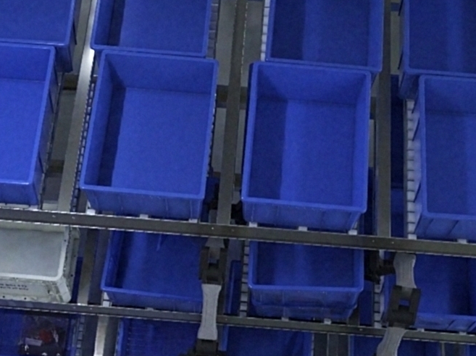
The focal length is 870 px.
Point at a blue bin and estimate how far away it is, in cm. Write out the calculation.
Pixel: (327, 309)
Opposite edges: (255, 307), (352, 309)
Size in the image = √((352 − 255)² + (309 − 307)²) = 97 px
Real size ≈ 34.5 cm
Depth = focal length × real size / size in the image = 870 × 34.5 / 97 = 309.4 cm
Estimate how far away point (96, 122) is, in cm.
267.6
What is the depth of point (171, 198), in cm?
258.8
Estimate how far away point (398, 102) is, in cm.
354.5
